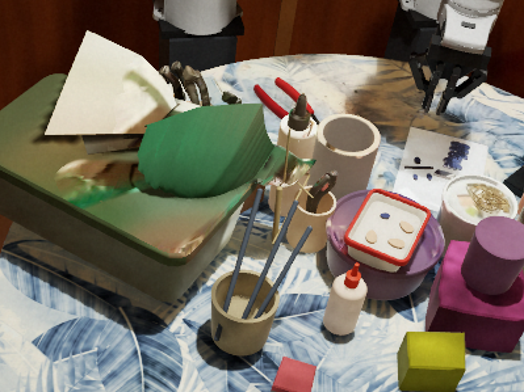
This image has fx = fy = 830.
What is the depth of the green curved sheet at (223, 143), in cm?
118.3
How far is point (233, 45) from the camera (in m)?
1.712
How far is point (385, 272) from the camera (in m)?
1.221
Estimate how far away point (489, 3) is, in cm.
122.2
